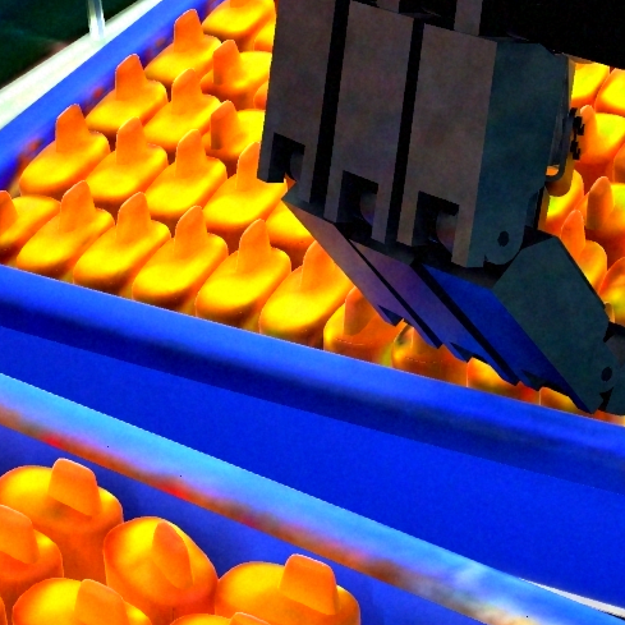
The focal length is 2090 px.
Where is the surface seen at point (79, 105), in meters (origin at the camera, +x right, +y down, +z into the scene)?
(-0.086, -0.077, 0.777)

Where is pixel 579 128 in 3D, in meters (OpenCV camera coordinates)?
(0.084, -0.058, 0.661)

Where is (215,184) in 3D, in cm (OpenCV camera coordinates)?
(-3.4, -4.5, 73.0)

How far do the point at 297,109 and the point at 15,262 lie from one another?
0.183m

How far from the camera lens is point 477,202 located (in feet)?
1.641

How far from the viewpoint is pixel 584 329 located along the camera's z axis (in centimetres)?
53.6

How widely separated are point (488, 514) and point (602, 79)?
21.2 cm

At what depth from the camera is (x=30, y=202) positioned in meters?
0.726

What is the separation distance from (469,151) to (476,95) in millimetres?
14

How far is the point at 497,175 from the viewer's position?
50.2 centimetres

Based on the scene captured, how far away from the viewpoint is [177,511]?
1.931 ft

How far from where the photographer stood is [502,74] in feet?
1.620

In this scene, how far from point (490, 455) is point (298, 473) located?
9.3 cm

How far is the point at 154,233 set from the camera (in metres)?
0.706

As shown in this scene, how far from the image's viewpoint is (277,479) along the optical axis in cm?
68.9

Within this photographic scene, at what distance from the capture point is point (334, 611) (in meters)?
0.543
